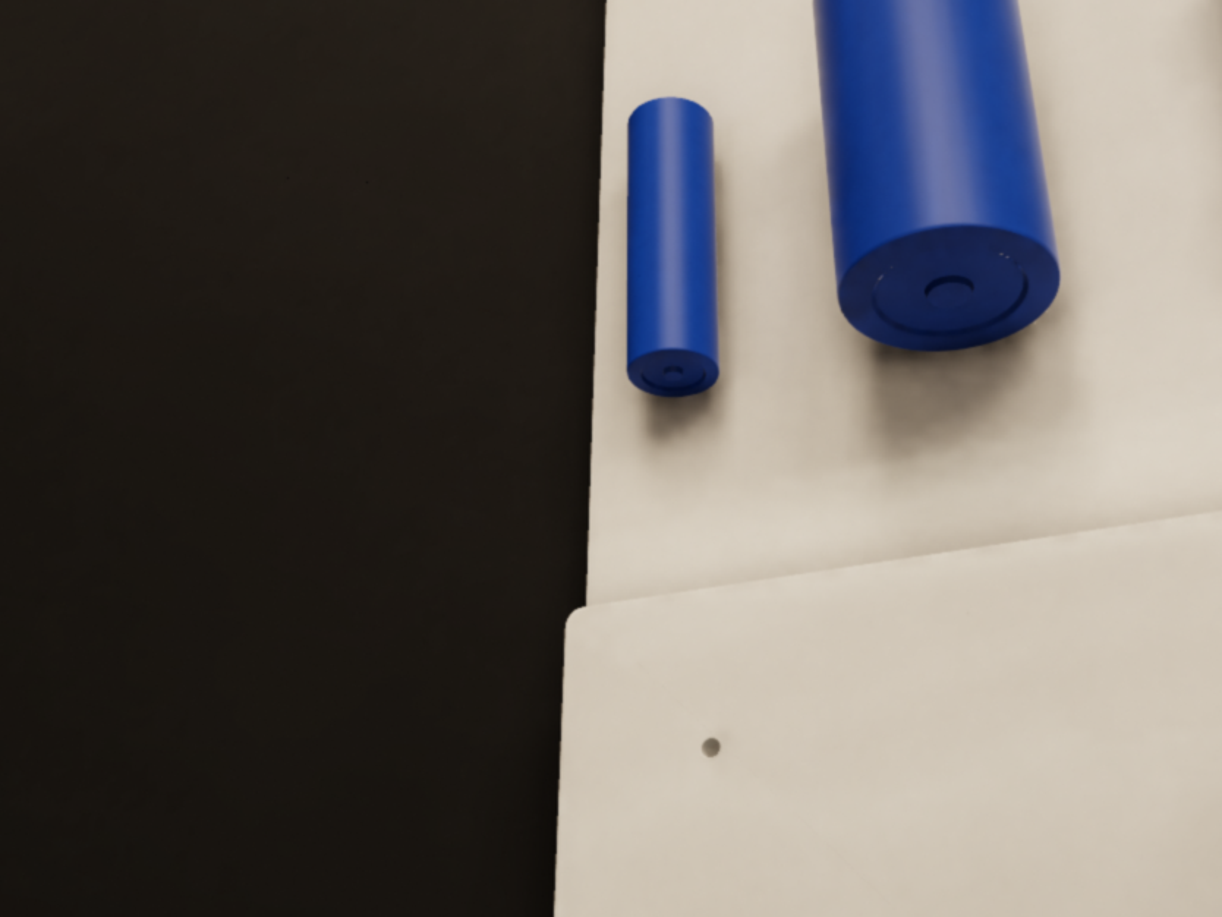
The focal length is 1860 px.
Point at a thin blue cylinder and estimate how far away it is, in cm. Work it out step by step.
Pixel: (680, 265)
Opposite edges: (673, 97), (673, 396)
Size in pixels = 396 − 97 = 299 px
True size ≈ 5.1 cm
Distance = focal length × true size / size in pixels = 1860 × 5.1 / 299 = 31.7 cm
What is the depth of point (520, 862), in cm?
27.3
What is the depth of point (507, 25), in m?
0.36
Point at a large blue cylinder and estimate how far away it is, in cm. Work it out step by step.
Pixel: (967, 251)
Opposite edges: (825, 146), (1038, 127)
Size in pixels = √((1038 − 825)² + (146 − 127)²) = 214 px
True size ≈ 3.2 cm
Distance = focal length × true size / size in pixels = 1860 × 3.2 / 214 = 27.8 cm
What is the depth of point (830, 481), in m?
0.28
